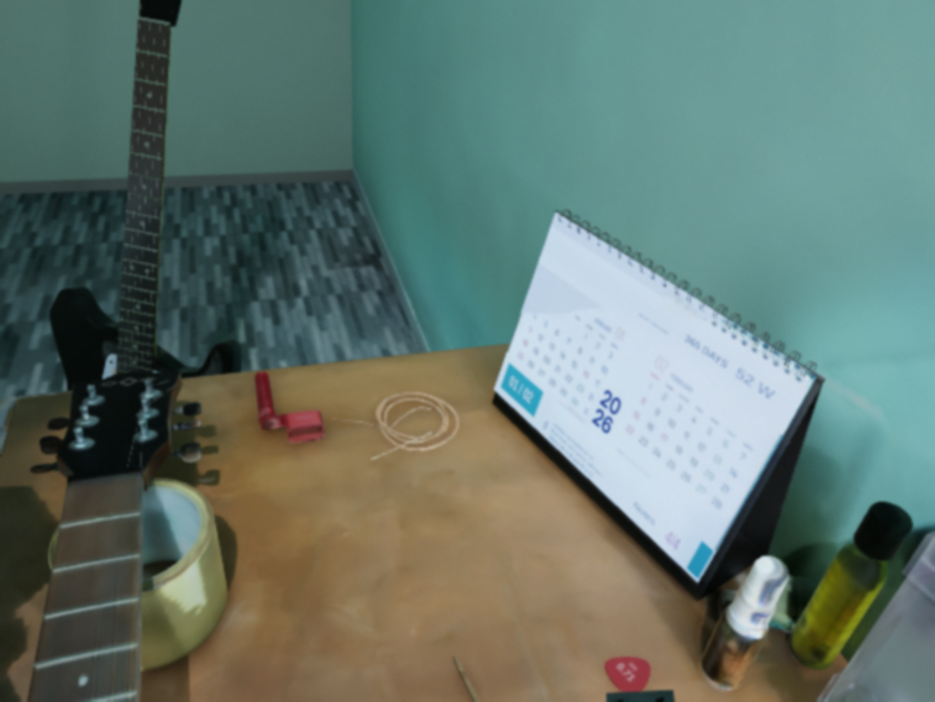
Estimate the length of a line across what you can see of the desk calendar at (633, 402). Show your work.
Actual size ≈ 25.3 cm
Edge pixels: (515, 327), (785, 500)
Size in the image = √((785 - 515)² + (500 - 327)²) = 321 px
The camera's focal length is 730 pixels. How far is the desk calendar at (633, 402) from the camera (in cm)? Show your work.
Distance from the camera = focal length × actual size / size in the image = 730 × 25.3 / 321 = 57.5 cm
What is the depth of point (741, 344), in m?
0.479
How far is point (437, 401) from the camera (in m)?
0.680
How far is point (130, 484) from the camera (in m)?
0.445
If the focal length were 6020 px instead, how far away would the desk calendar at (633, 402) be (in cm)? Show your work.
Distance from the camera = focal length × actual size / size in the image = 6020 × 25.3 / 321 = 474.5 cm
